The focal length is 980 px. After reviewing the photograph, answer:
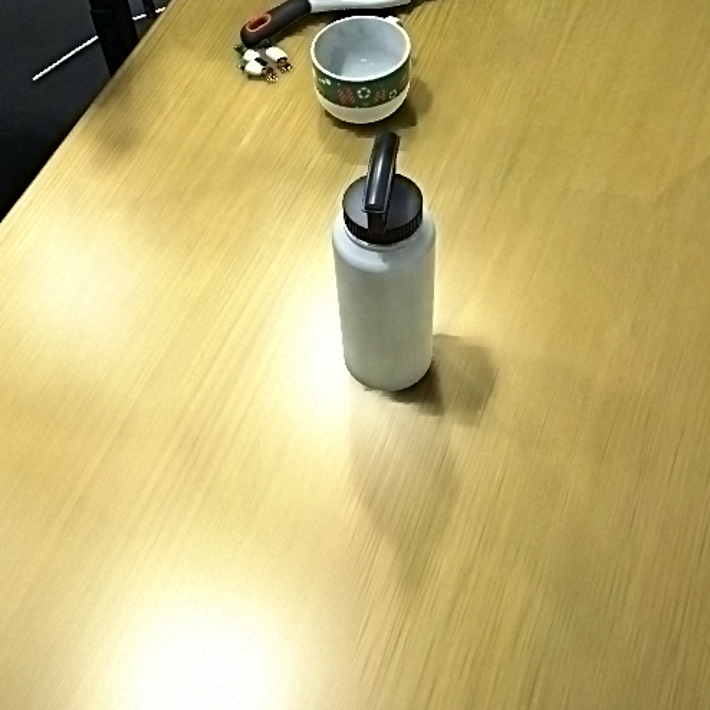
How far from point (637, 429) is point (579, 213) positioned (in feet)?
0.91

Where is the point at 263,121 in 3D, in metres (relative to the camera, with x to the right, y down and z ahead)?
(-0.115, -0.295, 1.217)

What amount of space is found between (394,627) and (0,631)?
13.78 inches

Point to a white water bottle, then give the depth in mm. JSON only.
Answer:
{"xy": [381, 321], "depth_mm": 885}

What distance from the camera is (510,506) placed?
3.003 feet

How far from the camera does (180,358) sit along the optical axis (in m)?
1.02

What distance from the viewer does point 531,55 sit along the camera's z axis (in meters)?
1.26

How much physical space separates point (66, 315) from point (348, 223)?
0.40 meters

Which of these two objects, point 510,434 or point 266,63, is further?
point 266,63

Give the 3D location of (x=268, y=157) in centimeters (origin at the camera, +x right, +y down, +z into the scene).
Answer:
(-10.6, -24.2, 118.1)

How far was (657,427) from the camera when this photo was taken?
0.95m

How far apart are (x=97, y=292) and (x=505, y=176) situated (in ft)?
1.60

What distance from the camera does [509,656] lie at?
2.760 feet

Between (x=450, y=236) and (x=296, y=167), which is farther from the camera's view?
(x=296, y=167)

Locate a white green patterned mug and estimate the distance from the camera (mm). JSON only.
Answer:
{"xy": [335, 56], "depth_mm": 1217}

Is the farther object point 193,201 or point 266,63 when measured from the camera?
point 266,63

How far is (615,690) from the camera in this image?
82.3cm

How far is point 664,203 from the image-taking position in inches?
43.69

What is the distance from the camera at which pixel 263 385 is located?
999 mm
